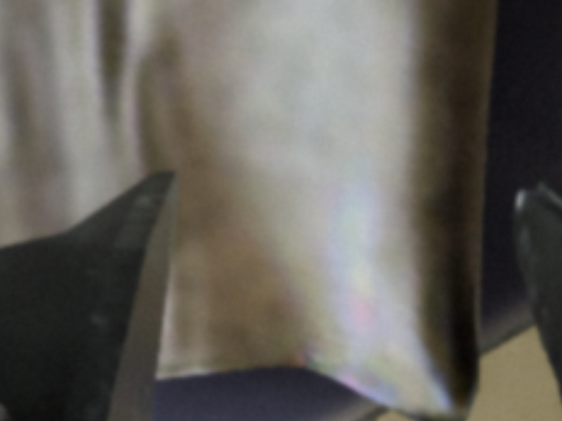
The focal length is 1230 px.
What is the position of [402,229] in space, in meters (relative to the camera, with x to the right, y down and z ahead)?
(0.015, 0.002, 0.147)

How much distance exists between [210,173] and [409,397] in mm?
37

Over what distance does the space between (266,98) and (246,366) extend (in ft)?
0.114

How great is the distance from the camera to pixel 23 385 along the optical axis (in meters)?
0.080

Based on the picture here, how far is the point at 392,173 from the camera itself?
146 millimetres

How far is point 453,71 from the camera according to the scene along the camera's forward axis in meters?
0.141

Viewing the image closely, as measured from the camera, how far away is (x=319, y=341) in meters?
0.153

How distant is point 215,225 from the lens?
6.15 inches

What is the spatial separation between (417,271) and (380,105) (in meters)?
0.020

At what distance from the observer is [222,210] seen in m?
0.156

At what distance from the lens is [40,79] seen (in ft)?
0.516

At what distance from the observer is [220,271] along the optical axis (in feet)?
0.512

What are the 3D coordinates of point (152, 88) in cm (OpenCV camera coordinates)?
(-1.6, -1.6, 15.6)

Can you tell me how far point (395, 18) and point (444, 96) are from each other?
0.035 ft

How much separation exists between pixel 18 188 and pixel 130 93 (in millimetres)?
19

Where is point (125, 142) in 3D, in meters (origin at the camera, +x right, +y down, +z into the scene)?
(-0.020, -0.009, 0.158)

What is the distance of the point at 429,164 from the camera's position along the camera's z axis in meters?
0.144
